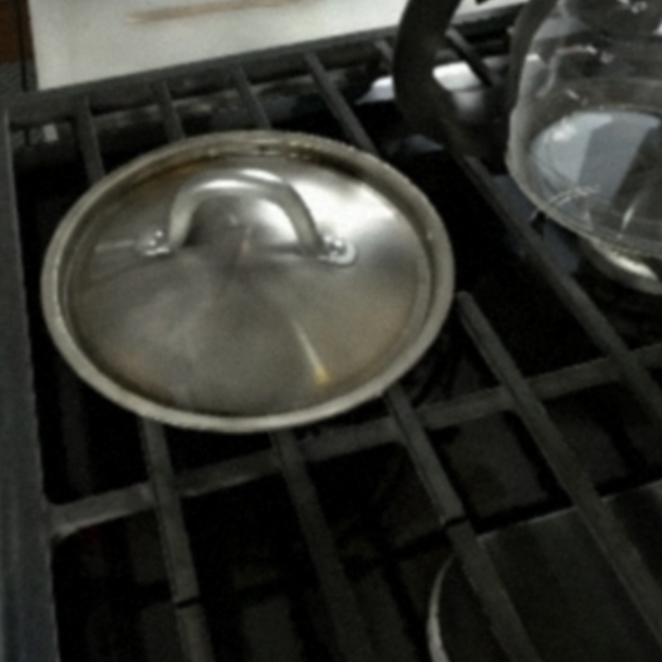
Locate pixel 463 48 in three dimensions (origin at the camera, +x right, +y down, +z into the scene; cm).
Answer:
(8.9, -18.9, 52.1)

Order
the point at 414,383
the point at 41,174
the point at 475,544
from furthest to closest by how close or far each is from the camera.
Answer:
the point at 41,174 > the point at 414,383 > the point at 475,544

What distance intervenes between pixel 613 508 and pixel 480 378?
0.322 ft

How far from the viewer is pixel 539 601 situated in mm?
330

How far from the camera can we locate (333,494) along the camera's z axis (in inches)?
15.23

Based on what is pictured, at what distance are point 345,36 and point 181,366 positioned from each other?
0.977 ft

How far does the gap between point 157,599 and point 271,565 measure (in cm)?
5.4

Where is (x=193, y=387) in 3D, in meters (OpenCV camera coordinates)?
(-0.059, 0.023, 0.336)

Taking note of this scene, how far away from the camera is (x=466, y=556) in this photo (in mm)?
303

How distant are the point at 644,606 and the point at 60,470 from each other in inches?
9.34

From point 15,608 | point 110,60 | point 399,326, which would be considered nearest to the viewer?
point 15,608

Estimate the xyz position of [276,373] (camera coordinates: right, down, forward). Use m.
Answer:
(-0.024, 0.017, 0.339)

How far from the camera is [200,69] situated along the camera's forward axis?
499mm

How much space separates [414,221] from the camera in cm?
40.7

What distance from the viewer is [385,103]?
0.541m

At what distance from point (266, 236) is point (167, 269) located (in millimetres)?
50

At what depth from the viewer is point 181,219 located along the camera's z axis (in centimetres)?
35.4

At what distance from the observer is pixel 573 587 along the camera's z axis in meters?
0.334

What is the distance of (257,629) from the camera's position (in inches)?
13.67

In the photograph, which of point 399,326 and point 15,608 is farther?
point 399,326

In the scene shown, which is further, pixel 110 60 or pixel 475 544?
pixel 110 60

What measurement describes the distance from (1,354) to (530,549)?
9.46 inches
